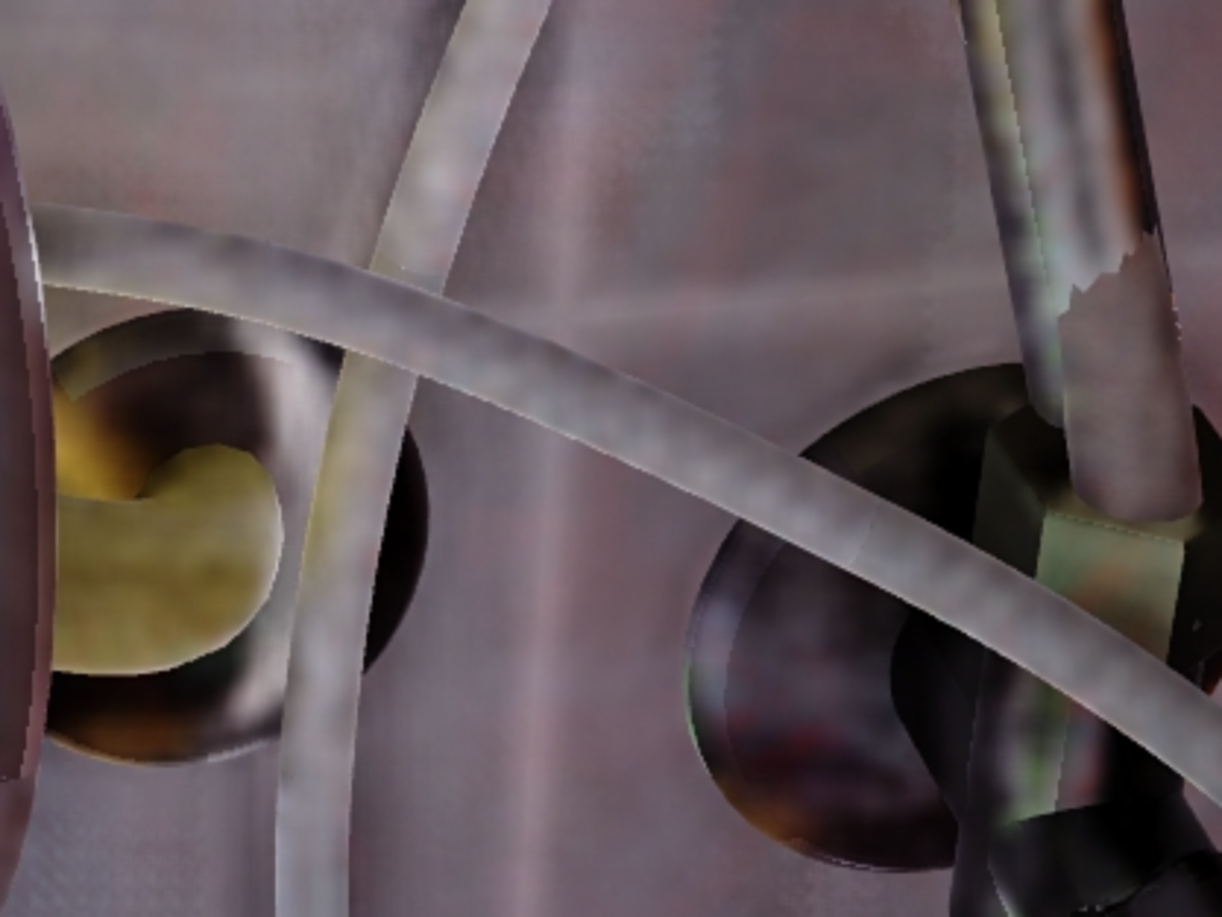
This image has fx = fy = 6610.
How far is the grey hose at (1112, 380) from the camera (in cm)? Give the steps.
Real size ≈ 1.0 cm
Endpoints: (1064, 386), (1186, 371)
Size in the image = √((1186 - 1064)² + (386 - 371)²) = 123 px
Depth = focal length · real size / size in the image = 6610 · 1.0 / 123 = 53.7 cm
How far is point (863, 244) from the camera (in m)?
0.579
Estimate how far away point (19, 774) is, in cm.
50.3
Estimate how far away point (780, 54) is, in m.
0.567
